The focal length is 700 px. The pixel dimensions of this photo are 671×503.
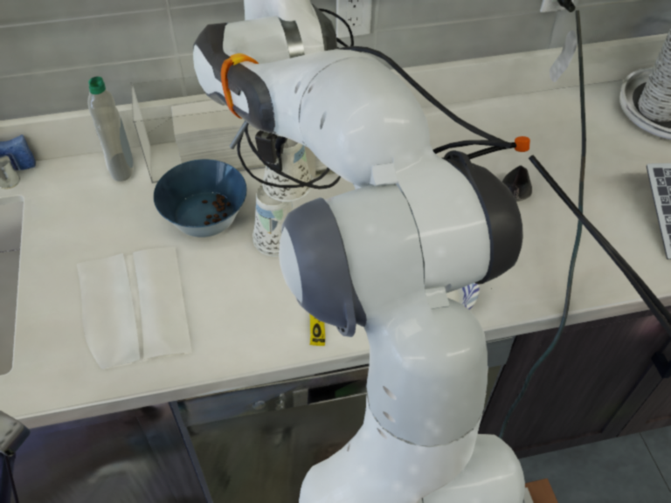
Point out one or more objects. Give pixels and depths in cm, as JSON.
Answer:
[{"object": "dish soap bottle", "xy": [112, 150], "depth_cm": 135.7}, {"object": "blue bowl", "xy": [190, 184], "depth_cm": 139.6}, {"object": "dark cord", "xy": [501, 435], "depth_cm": 152.4}, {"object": "white cloth", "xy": [153, 326], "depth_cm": 121.0}]

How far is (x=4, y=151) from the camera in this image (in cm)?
140.2

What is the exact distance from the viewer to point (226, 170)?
1379 mm

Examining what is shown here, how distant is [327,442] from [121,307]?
0.51 m

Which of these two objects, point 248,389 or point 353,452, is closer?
point 353,452

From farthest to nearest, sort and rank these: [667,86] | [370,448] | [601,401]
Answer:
[601,401] > [667,86] > [370,448]

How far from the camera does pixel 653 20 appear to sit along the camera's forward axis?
5.128 feet

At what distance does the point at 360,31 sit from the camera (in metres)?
1.41

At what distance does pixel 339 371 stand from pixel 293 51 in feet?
1.91

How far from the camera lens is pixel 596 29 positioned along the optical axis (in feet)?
5.07

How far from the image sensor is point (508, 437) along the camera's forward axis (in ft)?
5.74

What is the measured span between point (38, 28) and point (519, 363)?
1109 mm

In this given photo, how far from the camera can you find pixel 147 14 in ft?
4.21

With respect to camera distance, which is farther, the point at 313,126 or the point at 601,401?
the point at 601,401

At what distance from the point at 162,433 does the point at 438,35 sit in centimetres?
96.6

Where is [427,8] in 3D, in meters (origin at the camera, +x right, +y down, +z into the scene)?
(0.185, -0.488, 1.407)

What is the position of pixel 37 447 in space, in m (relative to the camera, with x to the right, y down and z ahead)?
(-0.533, 0.350, 1.253)

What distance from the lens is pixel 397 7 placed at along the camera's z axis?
4.560 feet
